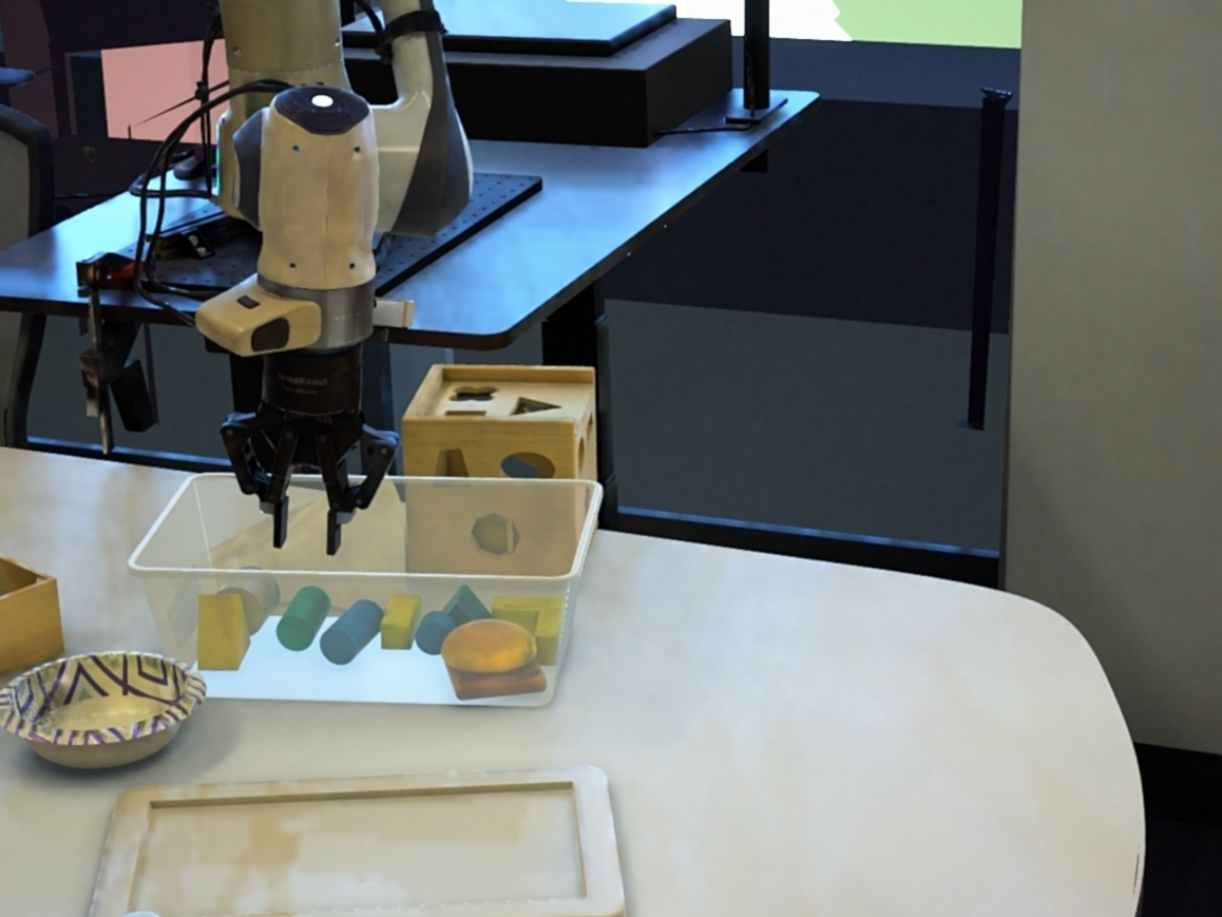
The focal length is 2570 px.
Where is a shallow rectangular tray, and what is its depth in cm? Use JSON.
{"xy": [196, 876], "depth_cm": 166.1}
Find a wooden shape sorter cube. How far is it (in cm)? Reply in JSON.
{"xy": [510, 431], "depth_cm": 205.8}
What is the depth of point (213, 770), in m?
1.81
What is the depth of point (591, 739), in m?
1.84
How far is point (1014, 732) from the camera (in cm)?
183.4
